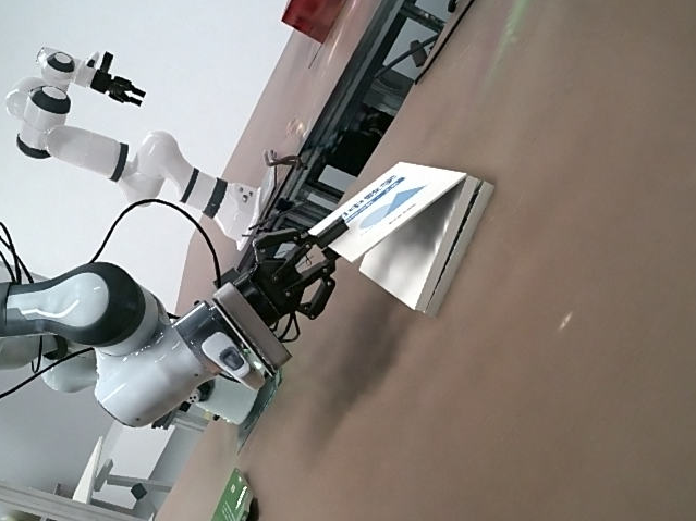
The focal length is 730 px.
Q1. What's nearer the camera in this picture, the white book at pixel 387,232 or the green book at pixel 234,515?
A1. I'd say the white book.

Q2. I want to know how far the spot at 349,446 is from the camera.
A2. Looks like 96.6 centimeters.

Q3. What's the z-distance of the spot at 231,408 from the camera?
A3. It's 137.5 centimeters away.

